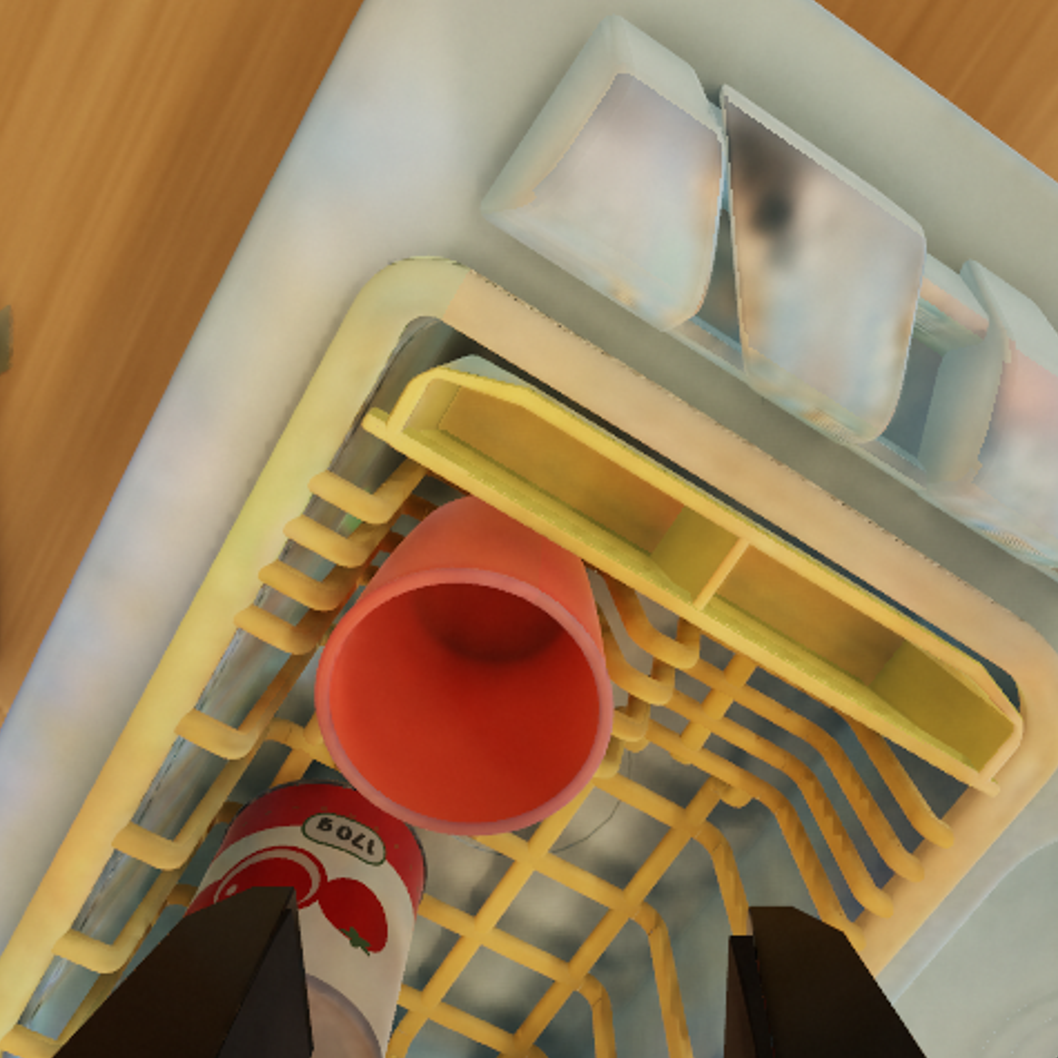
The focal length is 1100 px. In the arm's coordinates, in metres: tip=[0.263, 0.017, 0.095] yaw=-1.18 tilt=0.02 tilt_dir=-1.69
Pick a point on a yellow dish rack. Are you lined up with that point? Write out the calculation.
Yellow dish rack: pixel (549, 468)
Where the gripper would land: (530, 813)
Error right in the image ≈ 0.001 m
Error up in the image ≈ 0.040 m
Image right, in the arm's axes = (cos(yaw), sin(yaw)) = (cos(-1.18), sin(-1.18)) = (0.381, -0.925)
Image up, in the arm's axes = (-sin(yaw), cos(yaw)) = (0.925, 0.381)
Move = error right × image right + error up × image up = 0.001 × (0.381, -0.925) + 0.040 × (0.925, 0.381) = (0.037, 0.014) m
New position = tip + move = (0.263, 0.017) + (0.037, 0.014) = (0.300, 0.031) m
Distance to move = √(0.037² + 0.014²) = 0.040 m
Lined up (within 0.02 m)? 0.040 ≥ 0.02, so no
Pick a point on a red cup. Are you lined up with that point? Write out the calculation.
Red cup: pixel (482, 667)
Where the gripper would land: (530, 813)
Error right in the image ≈ -0.011 m
Error up in the image ≈ 0.002 m
Image right, in the arm's axes = (cos(yaw), sin(yaw)) = (cos(-1.18), sin(-1.18)) = (0.381, -0.925)
Image up, in the arm's axes = (-sin(yaw), cos(yaw)) = (0.925, 0.381)
Move = error right × image right + error up × image up = -0.011 × (0.381, -0.925) + 0.002 × (0.925, 0.381) = (-0.002, 0.011) m
New position = tip + move = (0.263, 0.017) + (-0.002, 0.011) = (0.261, 0.028) m
Distance to move = √((-0.002)² + 0.011²) = 0.011 m
Lined up (within 0.02 m)? 0.011 < 0.02, so yes
